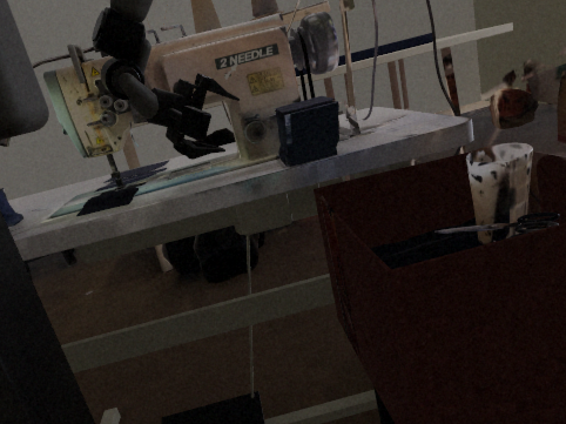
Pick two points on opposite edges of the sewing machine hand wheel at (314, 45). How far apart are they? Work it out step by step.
Actual size ≈ 10.7 cm
Opposite edges: (308, 15), (320, 73)
Size in pixels = sqrt((320 - 308)^2 + (73 - 15)^2) = 59 px
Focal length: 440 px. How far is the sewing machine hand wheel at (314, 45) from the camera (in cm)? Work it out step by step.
Depth = focal length * actual size / size in pixels = 440 * 10.7 / 59 = 79.8 cm
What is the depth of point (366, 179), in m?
0.797
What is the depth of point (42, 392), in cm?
39.8
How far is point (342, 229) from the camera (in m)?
0.612
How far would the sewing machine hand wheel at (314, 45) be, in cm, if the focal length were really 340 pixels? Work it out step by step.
Depth = focal length * actual size / size in pixels = 340 * 10.7 / 59 = 61.7 cm
